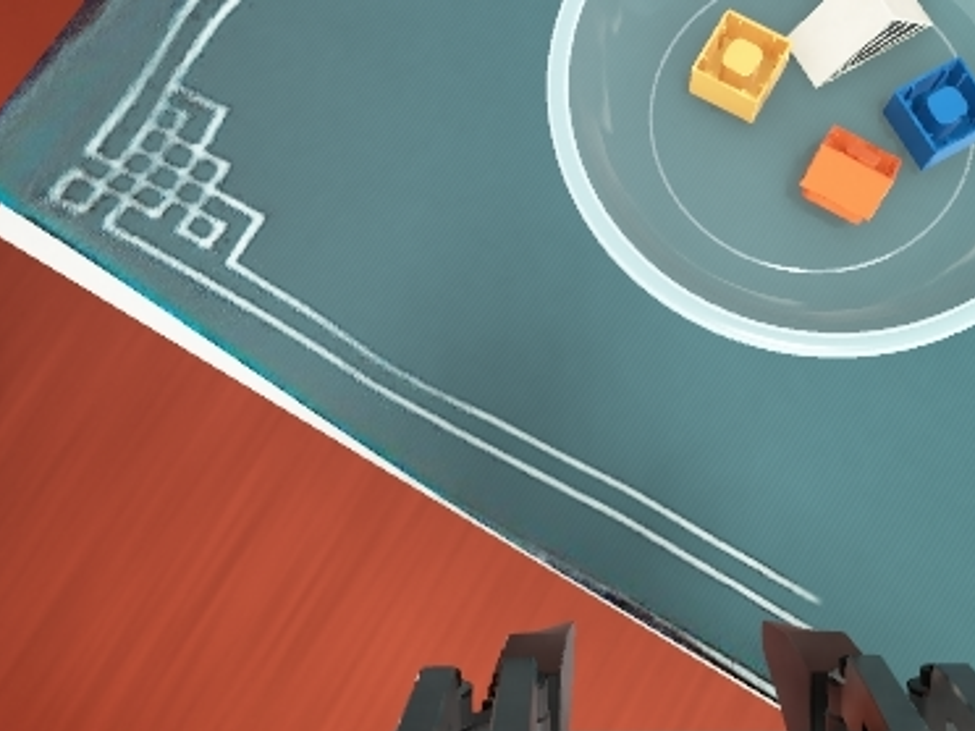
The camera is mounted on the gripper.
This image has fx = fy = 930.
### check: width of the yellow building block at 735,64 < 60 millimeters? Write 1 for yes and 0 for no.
1

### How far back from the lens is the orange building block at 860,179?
around 370 millimeters

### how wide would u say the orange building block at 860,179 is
around 32 millimeters

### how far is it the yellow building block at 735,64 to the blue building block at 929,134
around 85 millimeters

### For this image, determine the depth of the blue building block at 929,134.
around 382 millimeters

